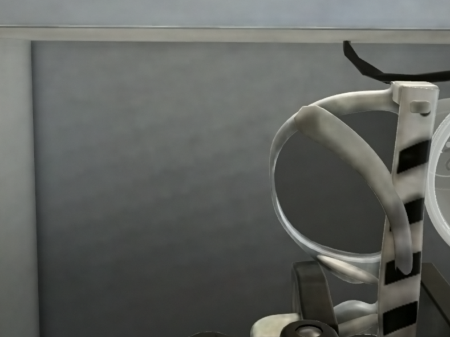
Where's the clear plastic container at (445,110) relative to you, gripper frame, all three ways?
0.100 meters right, 0.014 meters up and 0.240 meters forward, relative to the hand.
